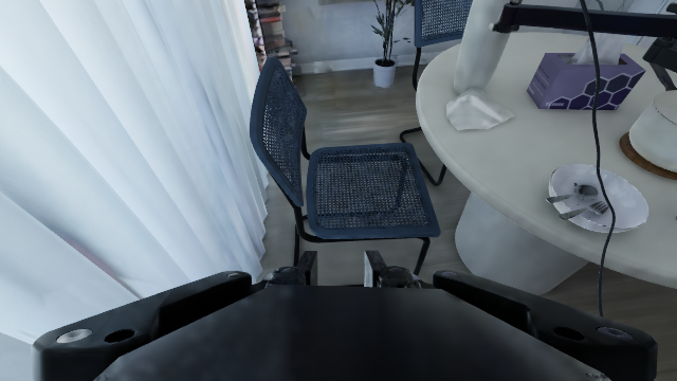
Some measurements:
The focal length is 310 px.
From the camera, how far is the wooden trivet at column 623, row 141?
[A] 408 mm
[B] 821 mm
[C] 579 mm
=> [B] 821 mm
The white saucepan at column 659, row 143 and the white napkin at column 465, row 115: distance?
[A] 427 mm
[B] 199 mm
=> [A] 427 mm
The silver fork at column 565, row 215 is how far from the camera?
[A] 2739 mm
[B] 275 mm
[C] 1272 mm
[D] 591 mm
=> [D] 591 mm
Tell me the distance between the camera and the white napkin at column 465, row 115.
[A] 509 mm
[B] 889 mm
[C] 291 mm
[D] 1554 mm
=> [B] 889 mm
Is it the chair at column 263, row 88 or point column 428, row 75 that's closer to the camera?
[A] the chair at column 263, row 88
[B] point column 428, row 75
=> [A] the chair at column 263, row 88
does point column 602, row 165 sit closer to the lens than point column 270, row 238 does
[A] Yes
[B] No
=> [A] Yes
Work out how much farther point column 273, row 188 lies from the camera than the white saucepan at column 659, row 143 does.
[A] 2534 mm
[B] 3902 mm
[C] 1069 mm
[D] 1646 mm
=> [C] 1069 mm
